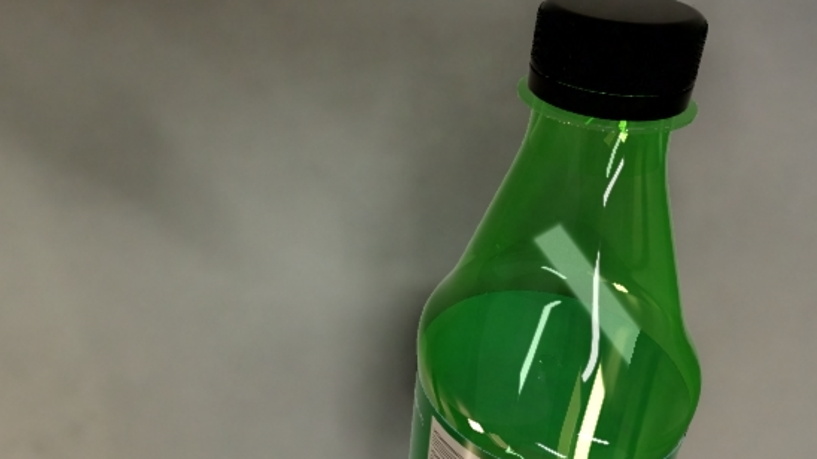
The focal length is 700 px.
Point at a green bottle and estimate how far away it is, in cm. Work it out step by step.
Position in the image: (510, 342)
Edges: (423, 308), (688, 329)
Size in the image = √((688 − 423)² + (329 − 308)²) = 266 px
True size ≈ 5.5 cm
Depth = focal length × true size / size in the image = 700 × 5.5 / 266 = 14.5 cm
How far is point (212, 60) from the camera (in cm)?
16.4
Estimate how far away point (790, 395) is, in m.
0.211
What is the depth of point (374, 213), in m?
0.184
